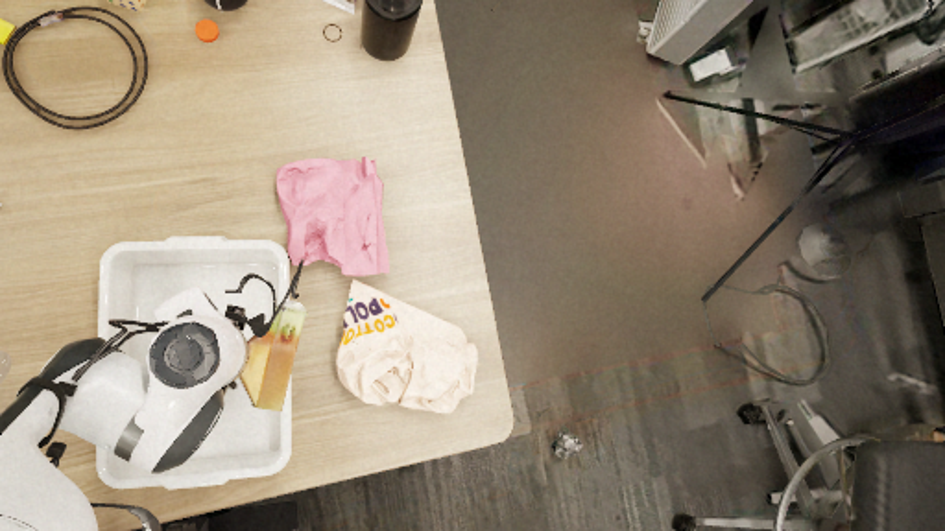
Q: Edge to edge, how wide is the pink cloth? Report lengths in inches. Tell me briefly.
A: Maybe 6.4 inches.
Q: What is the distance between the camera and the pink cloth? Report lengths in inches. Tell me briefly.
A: It's roughly 43.5 inches from the lens.
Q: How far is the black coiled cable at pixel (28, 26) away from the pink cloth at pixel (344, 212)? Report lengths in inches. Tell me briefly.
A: They're about 23.4 inches apart.
